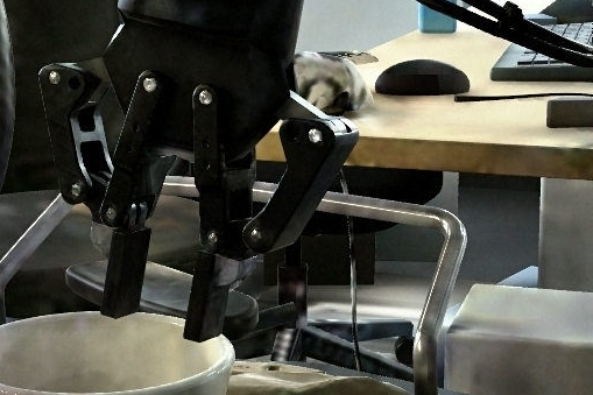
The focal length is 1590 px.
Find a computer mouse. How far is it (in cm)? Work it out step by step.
Pixel: (418, 79)
Edges: (377, 77), (466, 77)
Size in pixels = 466 − 377 = 89 px
Physical size ≈ 10.2 cm
Depth = focal length × physical size ÷ size in pixels = 1590 × 10.2 ÷ 89 = 182.2 cm
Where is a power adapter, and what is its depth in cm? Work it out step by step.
Pixel: (576, 117)
Edges: (569, 96), (569, 128)
Size in pixels = 128 − 96 = 32 px
Physical size ≈ 3.1 cm
Depth = focal length × physical size ÷ size in pixels = 1590 × 3.1 ÷ 32 = 154.0 cm
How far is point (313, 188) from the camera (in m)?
0.623
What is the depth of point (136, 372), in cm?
80.7
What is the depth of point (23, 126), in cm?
246.9
